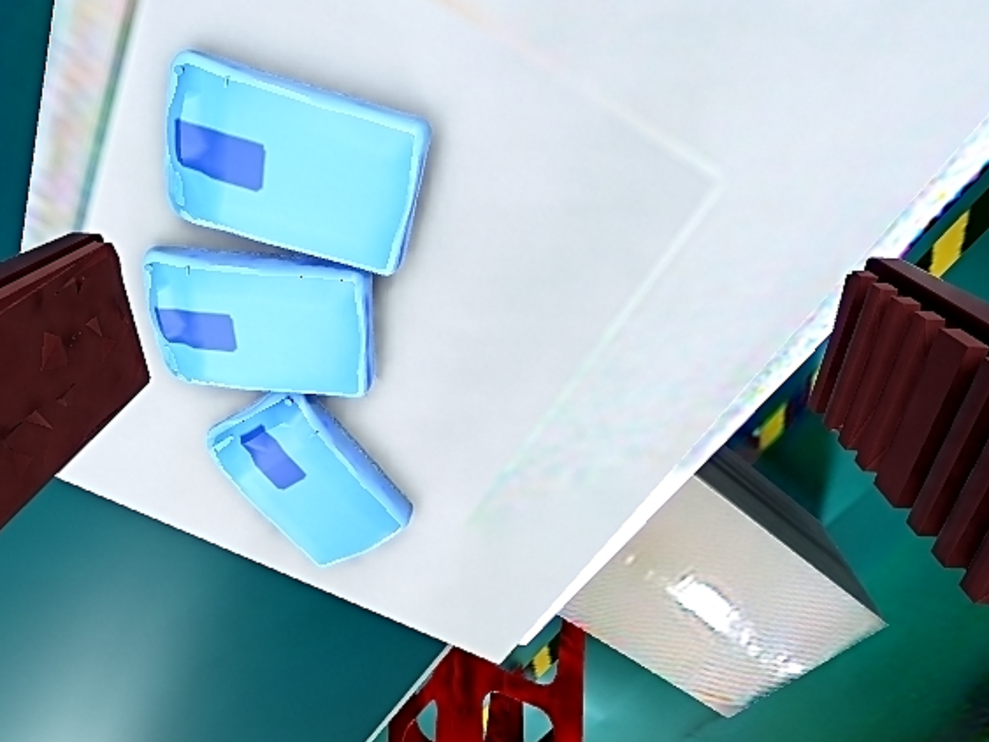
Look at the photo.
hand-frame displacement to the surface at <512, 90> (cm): right by 0.7 / up by 1.7 / forward by 16.8
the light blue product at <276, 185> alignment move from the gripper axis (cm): left by 8.2 / down by 1.6
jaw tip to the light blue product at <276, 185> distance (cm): 17.3
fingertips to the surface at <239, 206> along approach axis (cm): 15.2
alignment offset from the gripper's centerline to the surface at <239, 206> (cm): left by 9.8 / down by 2.4
